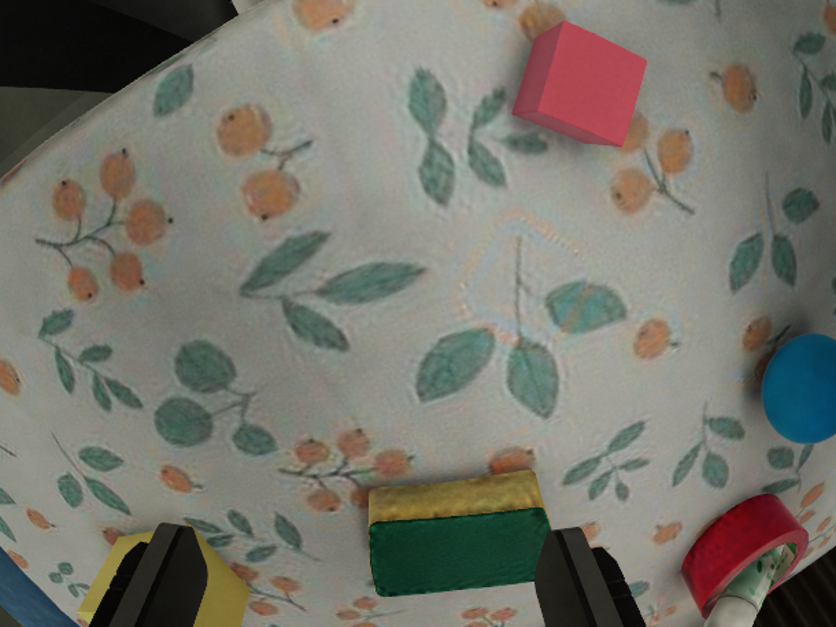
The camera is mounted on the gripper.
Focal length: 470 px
Q: How far must the arm move sideways so the gripper is aligned with the red tape roll near <738, 526>, in centimeters? No need to be exact.
A: right 25 cm
Q: the move, not forward, that aims the claw at the pink cube near <561, 73>, in centimeters? No need to be exact.
A: right 6 cm and up 11 cm
Q: How far is it, along the gripper's heading, from the fingertips to the blue ball near <818, 398>, in centimeters? No need to be exact.
A: 6 cm
Q: how should u move the fingers to reach the spot at <746, 220> (side, height, depth)
Report lengths in centimeters. No need to be exact.
A: right 19 cm, up 6 cm and forward 12 cm
Q: Left of the end effector or right of it, where's the blue ball near <818, 398>?
A: right
Q: in my own camera frame should I move up or down so I'm pointing straight at the spot at <817, 135>
A: up
Q: gripper cam: up or down to line up with the red tape roll near <738, 526>?
A: down
